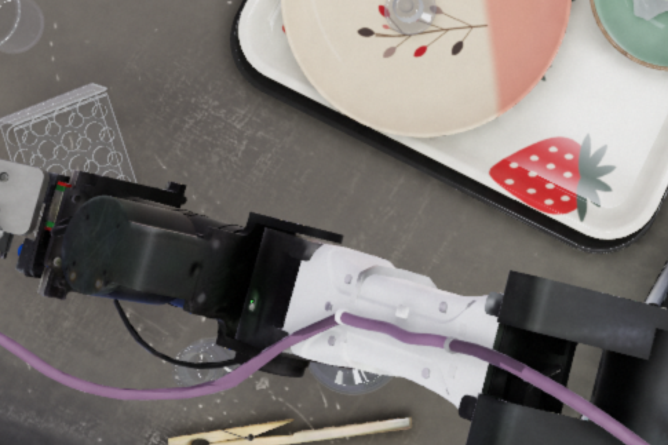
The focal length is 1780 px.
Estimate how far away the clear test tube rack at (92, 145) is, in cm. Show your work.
Real span ≈ 7.5 cm
Edge pixels: (24, 161), (119, 130)
Apparent span = √((119 − 24)² + (161 − 130)²) = 100 px
Distance = focal length × real span / apparent span = 1780 × 7.5 / 100 = 133.5 cm
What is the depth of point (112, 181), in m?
1.125
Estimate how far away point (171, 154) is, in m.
1.341
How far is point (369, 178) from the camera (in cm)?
133.0
